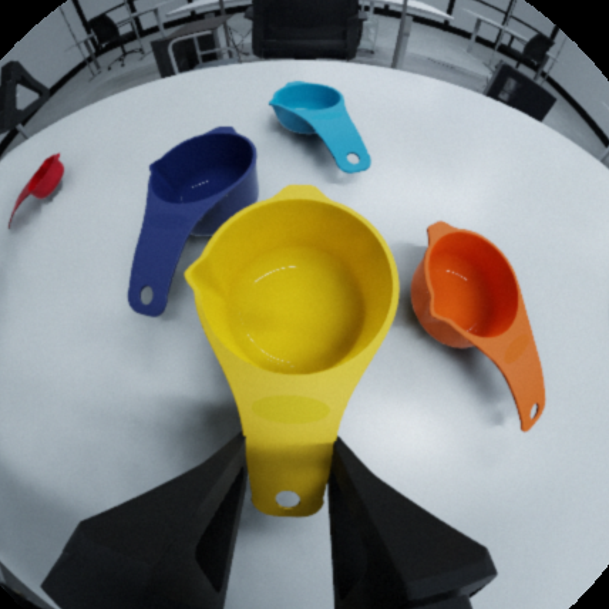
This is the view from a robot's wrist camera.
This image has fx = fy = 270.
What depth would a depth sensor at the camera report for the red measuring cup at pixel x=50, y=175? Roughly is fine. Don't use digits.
Twenty centimetres.
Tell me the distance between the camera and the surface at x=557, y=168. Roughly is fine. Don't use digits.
Twenty-five centimetres.
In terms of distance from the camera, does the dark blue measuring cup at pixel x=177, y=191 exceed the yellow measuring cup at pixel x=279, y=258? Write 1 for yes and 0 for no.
1
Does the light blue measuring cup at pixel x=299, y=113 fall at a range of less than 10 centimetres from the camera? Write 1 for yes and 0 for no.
0
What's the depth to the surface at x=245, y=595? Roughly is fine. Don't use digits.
Ten centimetres.
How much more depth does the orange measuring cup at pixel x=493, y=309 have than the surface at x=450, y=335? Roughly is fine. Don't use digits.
Two centimetres.
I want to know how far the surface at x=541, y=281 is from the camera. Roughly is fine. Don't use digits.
Eighteen centimetres.
